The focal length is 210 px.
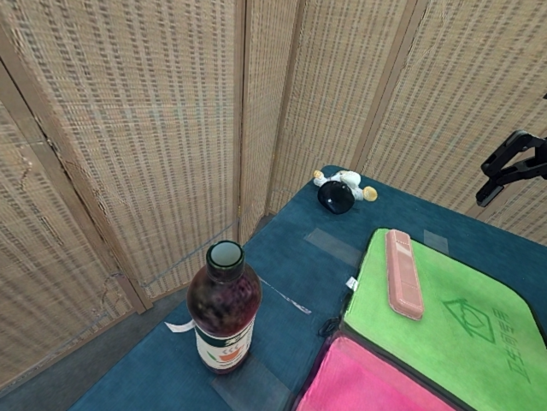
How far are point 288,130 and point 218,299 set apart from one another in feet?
3.90

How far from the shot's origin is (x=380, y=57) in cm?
83.9

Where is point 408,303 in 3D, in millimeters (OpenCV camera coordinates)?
(214, 155, 328)

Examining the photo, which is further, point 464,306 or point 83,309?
point 83,309

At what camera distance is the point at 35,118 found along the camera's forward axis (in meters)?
0.43

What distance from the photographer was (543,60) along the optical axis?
60.6 centimetres

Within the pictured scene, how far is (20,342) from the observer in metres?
0.65

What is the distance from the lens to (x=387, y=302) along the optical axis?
13.86 inches

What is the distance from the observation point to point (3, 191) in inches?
17.87

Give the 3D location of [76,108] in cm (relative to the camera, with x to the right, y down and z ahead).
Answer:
(-43.7, -21.5, 46.0)

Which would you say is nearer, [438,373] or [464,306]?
[438,373]

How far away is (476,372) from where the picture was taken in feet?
0.95

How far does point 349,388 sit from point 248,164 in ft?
2.64

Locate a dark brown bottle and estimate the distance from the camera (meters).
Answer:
(227, 337), 0.180 meters

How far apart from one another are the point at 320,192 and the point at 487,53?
2.437 feet

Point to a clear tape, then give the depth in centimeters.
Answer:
(325, 244), 44.2 centimeters

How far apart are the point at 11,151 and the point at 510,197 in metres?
1.47

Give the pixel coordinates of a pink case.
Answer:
(399,289)

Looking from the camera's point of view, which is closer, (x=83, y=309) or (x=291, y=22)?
(x=83, y=309)

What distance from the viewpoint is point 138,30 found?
17.70 inches
